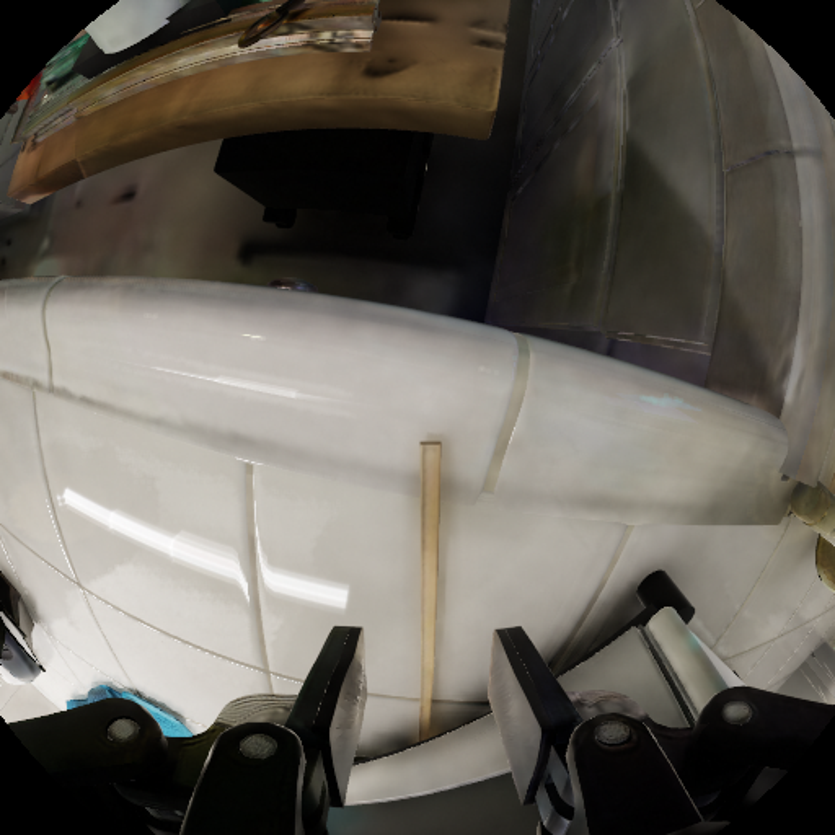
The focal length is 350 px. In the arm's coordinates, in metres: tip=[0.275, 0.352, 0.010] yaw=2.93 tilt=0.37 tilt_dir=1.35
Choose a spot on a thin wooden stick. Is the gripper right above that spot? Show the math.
Thin wooden stick: pixel (432, 519)
Going straight down, the gripper lands at: (427, 600)
Error right in the picture ≈ 0.001 m
Error up in the picture ≈ 0.028 m
Picture right, in the arm's axes = (cos(yaw), sin(yaw)) = (cos(2.93), sin(2.93)) = (-0.978, 0.210)
Picture up, in the arm's axes = (-sin(yaw), cos(yaw)) = (-0.210, -0.978)
Move = error right × picture right + error up × picture up = 0.001 × (-0.978, 0.210) + 0.028 × (-0.210, -0.978) = (-0.007, -0.027) m
Target = tip + move = (0.275, 0.352) + (-0.007, -0.027) = (0.268, 0.325) m
Distance to move = √((-0.007)² + (-0.027)²) = 0.028 m
Lined up (within 0.02 m)? 0.028 ≥ 0.02, so no
